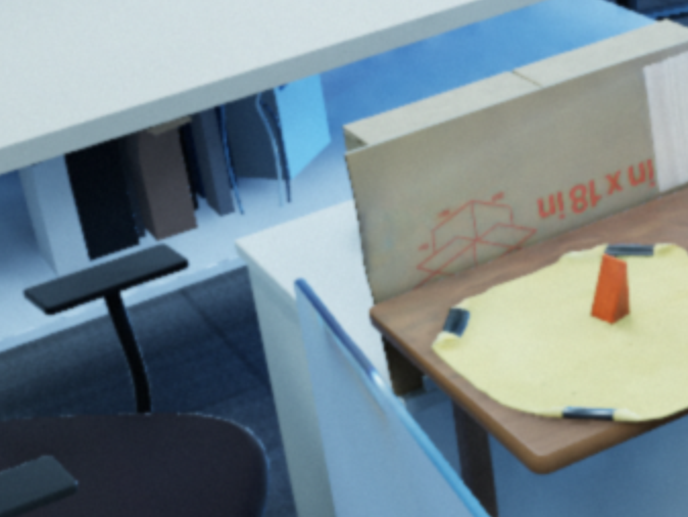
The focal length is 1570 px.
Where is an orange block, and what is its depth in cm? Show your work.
Position in the image: (615, 272)
Edges: (608, 322), (621, 259)
Size in the image = sqrt((621 - 608)**2 + (322 - 259)**2) = 64 px
Physical size ~ 6.3 cm
Depth = focal length * physical size / size in the image = 1570 * 6.3 / 64 = 154.5 cm
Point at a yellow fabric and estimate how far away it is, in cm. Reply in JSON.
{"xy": [554, 340], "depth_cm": 150.8}
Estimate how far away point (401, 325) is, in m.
1.578
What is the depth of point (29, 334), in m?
2.197
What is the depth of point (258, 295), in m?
2.073
